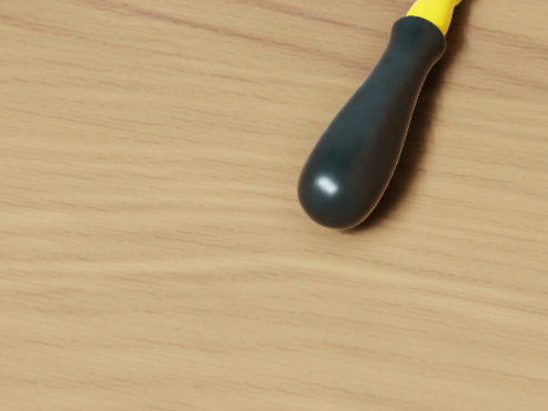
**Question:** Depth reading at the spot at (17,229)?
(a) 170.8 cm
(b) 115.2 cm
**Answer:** (b)

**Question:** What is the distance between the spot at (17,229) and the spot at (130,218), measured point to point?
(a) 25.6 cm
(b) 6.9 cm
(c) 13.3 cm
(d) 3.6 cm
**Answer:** (d)

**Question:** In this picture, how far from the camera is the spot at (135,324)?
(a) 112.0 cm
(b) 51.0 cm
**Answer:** (a)

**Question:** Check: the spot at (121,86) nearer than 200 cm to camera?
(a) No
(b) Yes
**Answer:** (b)

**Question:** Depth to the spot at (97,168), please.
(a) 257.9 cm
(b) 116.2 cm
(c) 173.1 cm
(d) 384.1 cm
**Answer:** (b)

